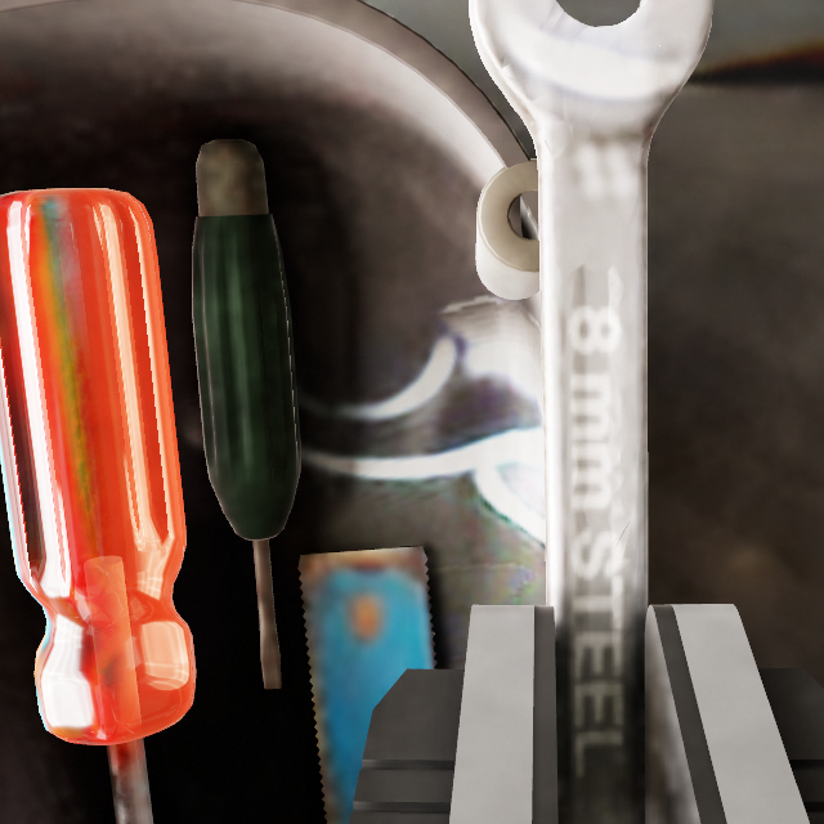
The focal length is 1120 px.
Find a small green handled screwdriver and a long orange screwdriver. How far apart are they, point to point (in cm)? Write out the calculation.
Small green handled screwdriver: pixel (241, 433), depth ≈ 18.7 cm
Long orange screwdriver: pixel (85, 380), depth ≈ 17.3 cm
Gap in the image plane ≈ 2.2 cm
Depth gap = 18.7 - 17.3 = 1.4 cm
Distance = √(gap in the image plane² + depth gap²) = √(2.2² + 1.4²) = 2.6 cm
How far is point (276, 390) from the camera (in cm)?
18.8
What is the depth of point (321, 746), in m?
0.210
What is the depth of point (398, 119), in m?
0.178
